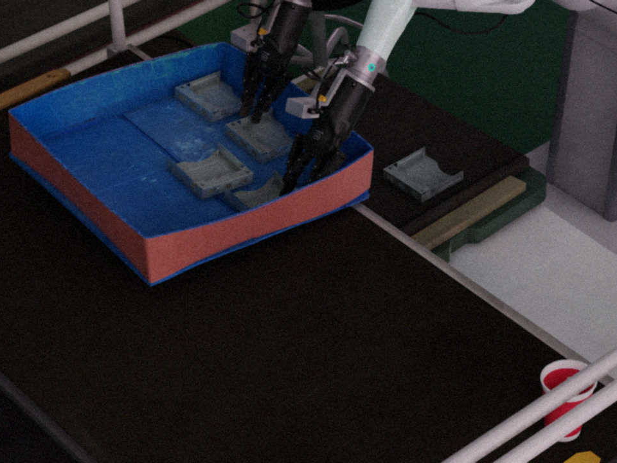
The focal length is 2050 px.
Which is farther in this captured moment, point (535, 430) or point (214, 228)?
point (214, 228)

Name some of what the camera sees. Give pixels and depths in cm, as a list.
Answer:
- silver metal accessory (219, 94): 400.1 cm

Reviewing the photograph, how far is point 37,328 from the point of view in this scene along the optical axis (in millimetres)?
3511

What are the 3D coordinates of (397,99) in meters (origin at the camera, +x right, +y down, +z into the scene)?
(0.188, -0.278, 4.328)

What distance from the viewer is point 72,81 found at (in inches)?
160.40

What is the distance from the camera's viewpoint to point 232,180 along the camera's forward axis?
12.246 ft

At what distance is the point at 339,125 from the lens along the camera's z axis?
3.664 metres

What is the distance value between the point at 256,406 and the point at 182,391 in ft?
0.421

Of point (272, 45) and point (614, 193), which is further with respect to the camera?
point (614, 193)

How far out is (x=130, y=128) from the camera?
3.877m

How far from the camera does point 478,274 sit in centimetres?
396.2

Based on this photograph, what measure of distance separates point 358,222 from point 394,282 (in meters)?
0.177

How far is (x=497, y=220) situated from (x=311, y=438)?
0.887 meters

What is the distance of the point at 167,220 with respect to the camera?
11.981ft

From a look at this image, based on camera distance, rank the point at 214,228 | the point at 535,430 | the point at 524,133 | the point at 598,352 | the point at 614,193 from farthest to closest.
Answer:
1. the point at 524,133
2. the point at 614,193
3. the point at 598,352
4. the point at 214,228
5. the point at 535,430

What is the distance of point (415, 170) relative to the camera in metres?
4.129

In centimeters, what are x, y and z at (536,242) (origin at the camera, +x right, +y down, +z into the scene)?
(44.9, 2.2, 403.3)

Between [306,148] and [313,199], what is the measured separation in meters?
0.099
